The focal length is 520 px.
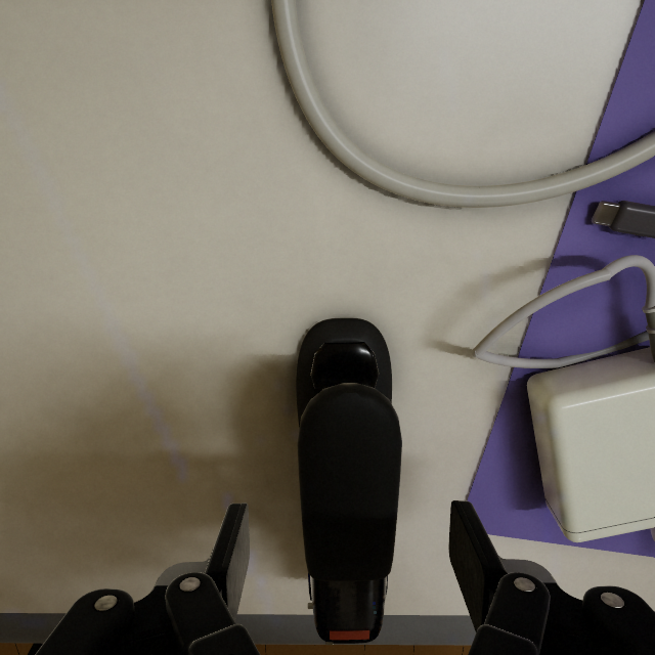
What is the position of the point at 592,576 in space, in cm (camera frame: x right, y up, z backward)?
(13.0, -12.2, -25.4)

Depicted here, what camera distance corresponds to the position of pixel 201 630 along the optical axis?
113 millimetres

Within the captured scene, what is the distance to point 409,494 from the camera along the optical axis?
9.20 inches

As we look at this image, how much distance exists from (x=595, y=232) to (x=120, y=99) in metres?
0.17

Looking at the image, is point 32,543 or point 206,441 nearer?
point 206,441

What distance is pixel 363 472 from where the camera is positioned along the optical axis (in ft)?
0.51

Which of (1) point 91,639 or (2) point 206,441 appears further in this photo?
(2) point 206,441

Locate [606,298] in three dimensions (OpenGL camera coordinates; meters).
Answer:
(0.105, 0.011, -0.195)

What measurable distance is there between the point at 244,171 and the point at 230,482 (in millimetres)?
134

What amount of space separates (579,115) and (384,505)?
0.14 m

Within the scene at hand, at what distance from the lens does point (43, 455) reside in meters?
0.22

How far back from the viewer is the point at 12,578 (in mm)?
253

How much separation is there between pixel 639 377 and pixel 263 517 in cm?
16.6

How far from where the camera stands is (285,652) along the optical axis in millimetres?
1316

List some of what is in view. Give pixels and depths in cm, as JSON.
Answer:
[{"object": "white charger cable", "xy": [510, 320], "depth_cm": 16.6}, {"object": "tangled white cables", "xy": [481, 197], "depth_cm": 17.3}, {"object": "black stapler", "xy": [344, 538], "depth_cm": 16.9}]

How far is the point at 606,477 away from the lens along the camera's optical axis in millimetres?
192

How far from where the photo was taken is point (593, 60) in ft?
0.54

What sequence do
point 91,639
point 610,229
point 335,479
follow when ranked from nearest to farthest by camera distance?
point 91,639 → point 335,479 → point 610,229
